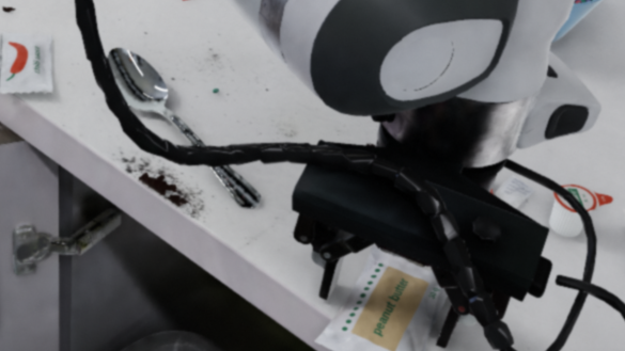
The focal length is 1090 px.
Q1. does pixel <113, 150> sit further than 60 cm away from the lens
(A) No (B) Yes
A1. B

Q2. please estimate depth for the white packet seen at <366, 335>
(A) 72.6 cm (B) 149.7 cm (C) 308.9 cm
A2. A

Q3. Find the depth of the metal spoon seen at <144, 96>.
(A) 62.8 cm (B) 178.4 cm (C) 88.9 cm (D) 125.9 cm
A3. C

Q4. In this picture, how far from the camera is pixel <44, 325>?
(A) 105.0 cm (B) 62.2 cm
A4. A

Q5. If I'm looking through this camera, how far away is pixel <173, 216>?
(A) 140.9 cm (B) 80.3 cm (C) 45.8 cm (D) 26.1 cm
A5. B

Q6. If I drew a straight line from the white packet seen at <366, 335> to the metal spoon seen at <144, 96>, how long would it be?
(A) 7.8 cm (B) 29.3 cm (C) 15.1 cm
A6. B

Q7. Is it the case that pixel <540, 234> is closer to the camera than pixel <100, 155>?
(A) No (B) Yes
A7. B

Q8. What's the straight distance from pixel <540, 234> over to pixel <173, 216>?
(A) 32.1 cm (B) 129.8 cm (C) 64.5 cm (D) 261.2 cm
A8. A

